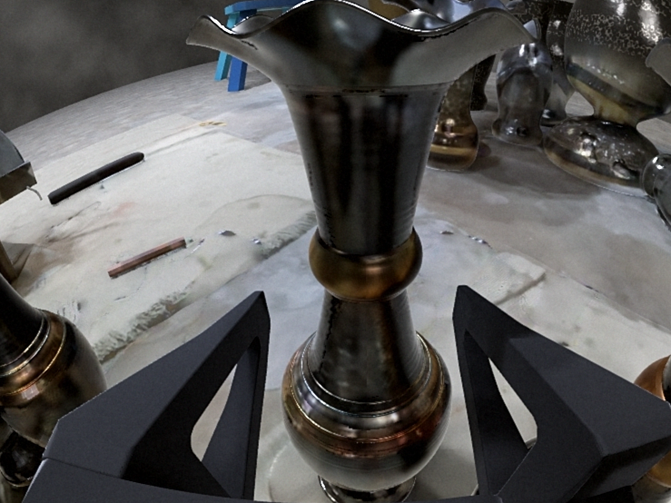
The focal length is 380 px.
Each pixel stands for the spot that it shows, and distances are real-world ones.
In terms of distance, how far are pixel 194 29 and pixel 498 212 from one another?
61.1 cm

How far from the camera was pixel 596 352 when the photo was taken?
0.340m

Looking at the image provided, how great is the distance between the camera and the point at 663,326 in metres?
0.357

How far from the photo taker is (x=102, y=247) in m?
0.569

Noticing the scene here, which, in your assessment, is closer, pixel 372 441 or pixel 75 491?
pixel 75 491

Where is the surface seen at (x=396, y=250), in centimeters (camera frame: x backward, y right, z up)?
(-12.8, 2.1, 0.0)

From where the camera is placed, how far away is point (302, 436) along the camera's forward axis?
170mm

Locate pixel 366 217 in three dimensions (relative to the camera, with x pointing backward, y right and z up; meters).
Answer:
(-0.116, 0.009, 0.010)

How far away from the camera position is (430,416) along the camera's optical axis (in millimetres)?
166

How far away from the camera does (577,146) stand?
715 mm

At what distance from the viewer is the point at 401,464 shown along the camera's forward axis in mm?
162

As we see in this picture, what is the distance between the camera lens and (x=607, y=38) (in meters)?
0.542

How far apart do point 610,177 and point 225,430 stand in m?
0.869

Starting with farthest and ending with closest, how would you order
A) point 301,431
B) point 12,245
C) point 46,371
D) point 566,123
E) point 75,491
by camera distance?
point 566,123
point 12,245
point 46,371
point 301,431
point 75,491

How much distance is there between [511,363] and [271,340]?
34.9 cm

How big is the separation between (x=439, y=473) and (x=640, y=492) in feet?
0.726

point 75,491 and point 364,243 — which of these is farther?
point 364,243
